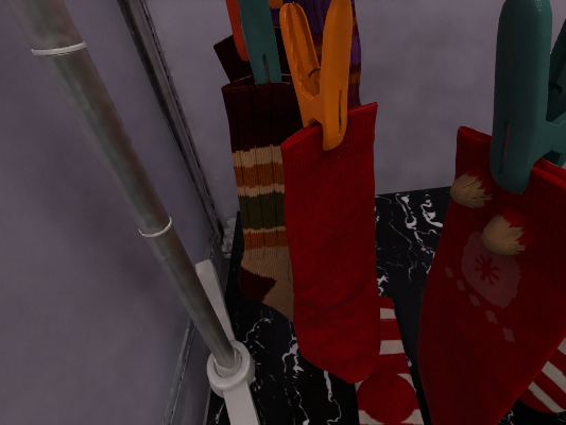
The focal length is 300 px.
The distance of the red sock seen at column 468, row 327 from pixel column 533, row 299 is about 51 mm.
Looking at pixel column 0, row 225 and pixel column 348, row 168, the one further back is pixel column 0, row 225.
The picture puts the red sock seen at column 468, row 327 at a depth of 159 mm.
